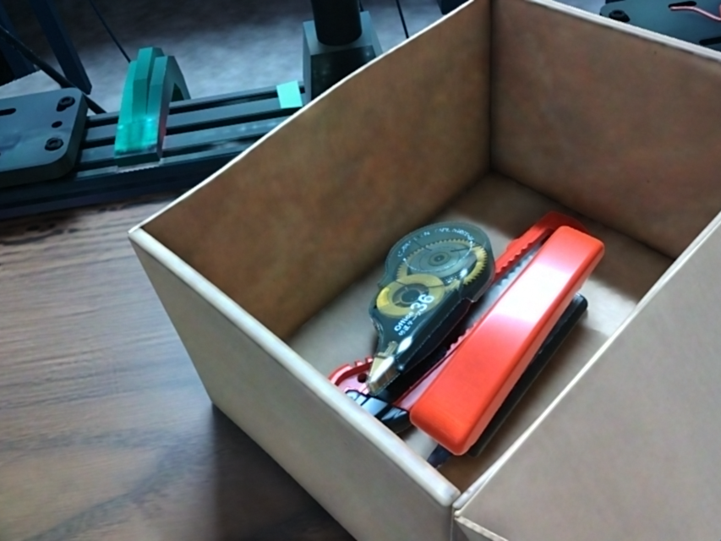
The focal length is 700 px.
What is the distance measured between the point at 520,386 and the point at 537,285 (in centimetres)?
4.1

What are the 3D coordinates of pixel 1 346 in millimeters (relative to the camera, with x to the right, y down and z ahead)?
(-168, 35, 329)

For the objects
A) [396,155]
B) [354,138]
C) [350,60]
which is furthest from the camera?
[350,60]

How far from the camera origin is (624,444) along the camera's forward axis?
0.171 m

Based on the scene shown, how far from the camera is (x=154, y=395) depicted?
30.1 centimetres

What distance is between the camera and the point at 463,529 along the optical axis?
15.0cm

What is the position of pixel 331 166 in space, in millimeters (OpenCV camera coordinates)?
(-12, -42, 283)

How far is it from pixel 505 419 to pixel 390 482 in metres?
0.109

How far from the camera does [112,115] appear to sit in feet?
1.361

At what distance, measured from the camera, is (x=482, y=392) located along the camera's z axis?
0.245 meters

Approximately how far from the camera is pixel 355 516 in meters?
0.224

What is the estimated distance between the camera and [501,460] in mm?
158

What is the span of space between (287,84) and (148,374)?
0.194 m

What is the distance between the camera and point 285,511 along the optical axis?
10.23 inches

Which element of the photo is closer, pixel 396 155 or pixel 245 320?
pixel 245 320

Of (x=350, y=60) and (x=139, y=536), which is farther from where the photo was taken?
(x=350, y=60)

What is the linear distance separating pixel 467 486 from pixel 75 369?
18.0cm
